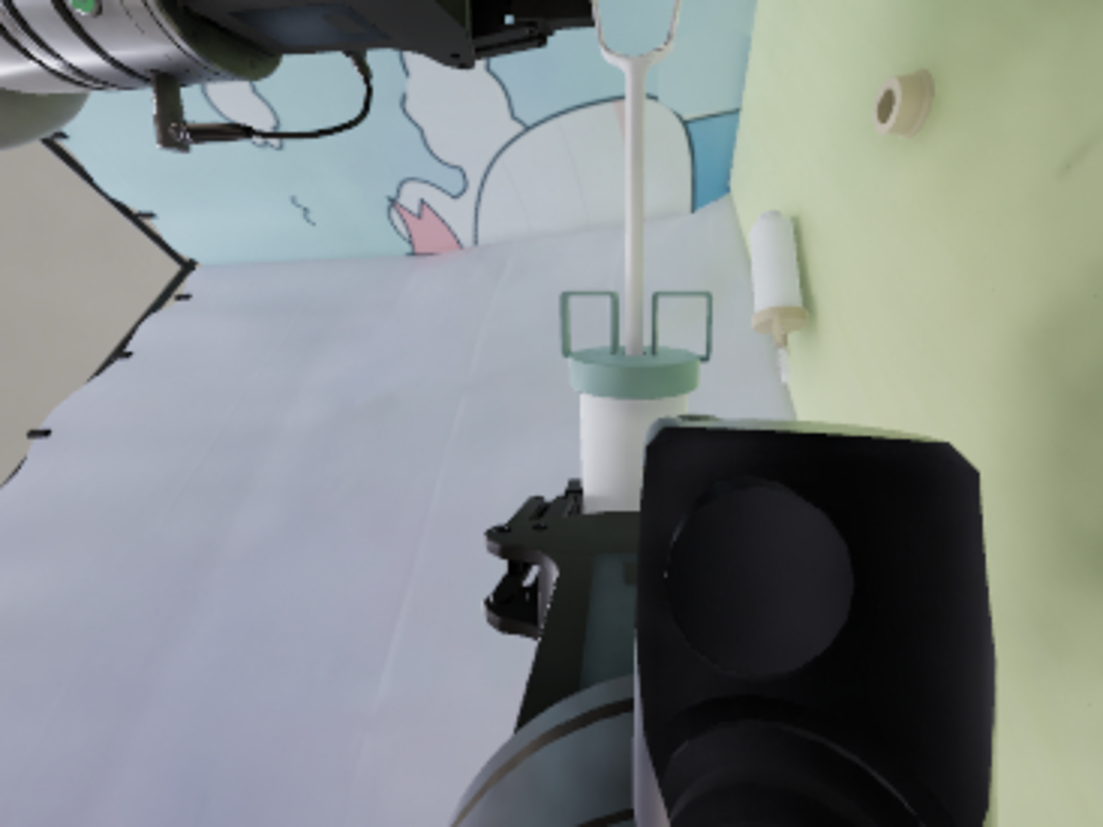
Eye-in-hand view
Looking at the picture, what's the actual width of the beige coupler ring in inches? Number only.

1.3

